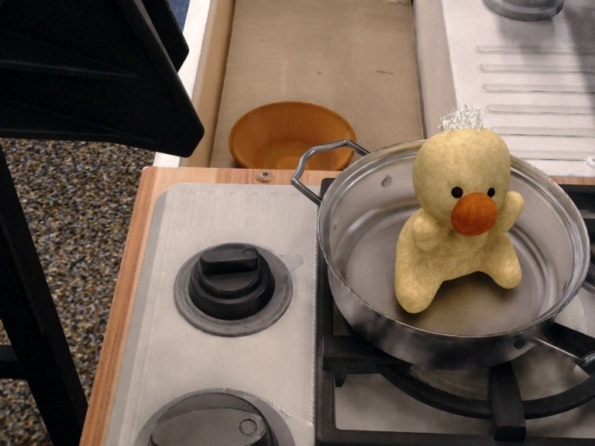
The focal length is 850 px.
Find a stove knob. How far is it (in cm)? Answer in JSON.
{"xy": [239, 281], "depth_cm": 34.0}
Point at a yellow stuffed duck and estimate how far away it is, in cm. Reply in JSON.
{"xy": [460, 181], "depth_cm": 28.5}
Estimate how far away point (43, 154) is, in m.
1.219
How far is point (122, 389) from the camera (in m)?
0.326
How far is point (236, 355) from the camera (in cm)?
33.3
